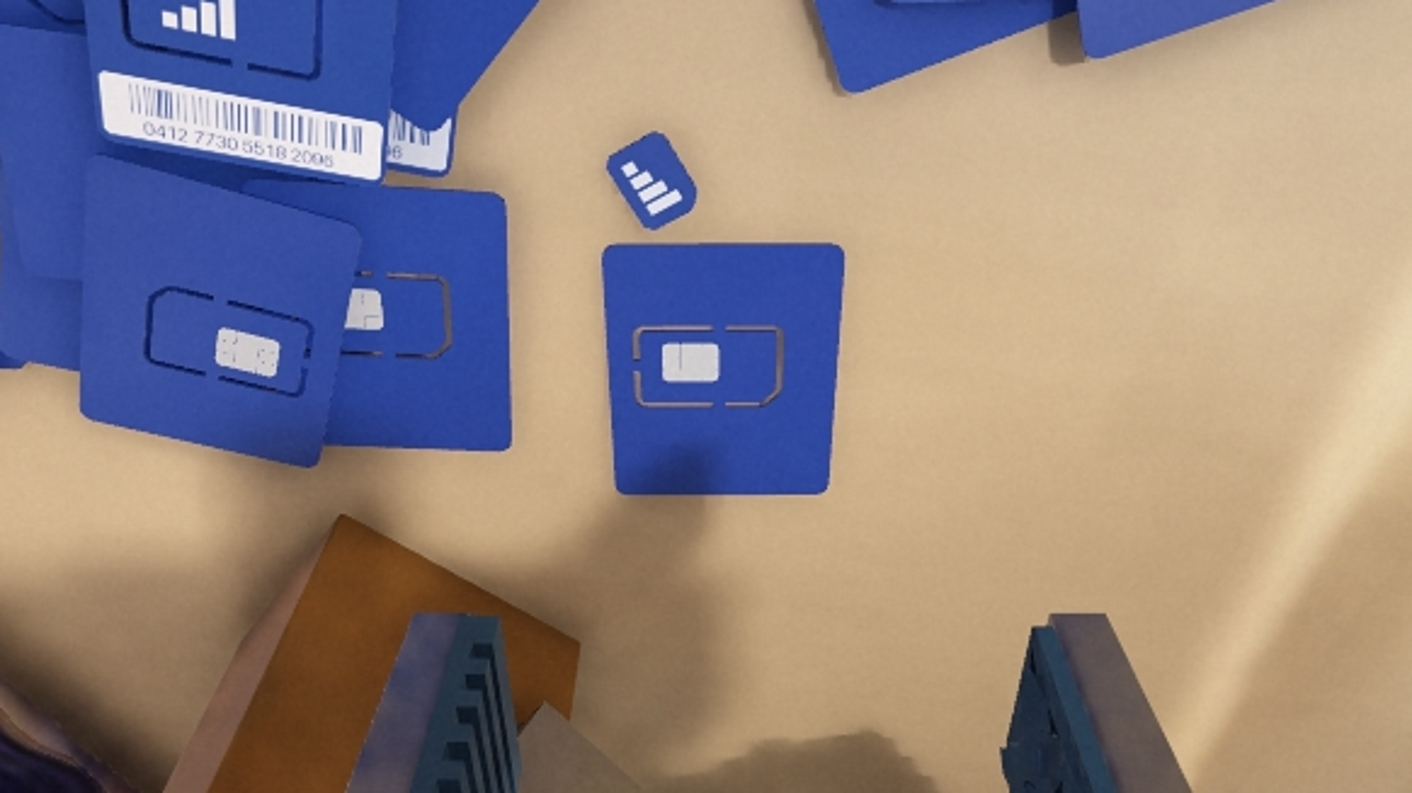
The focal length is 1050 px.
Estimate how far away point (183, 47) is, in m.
0.157
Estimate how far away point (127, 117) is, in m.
0.163
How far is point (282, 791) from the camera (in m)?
0.167
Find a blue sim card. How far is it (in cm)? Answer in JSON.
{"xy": [787, 272], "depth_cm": 18.8}
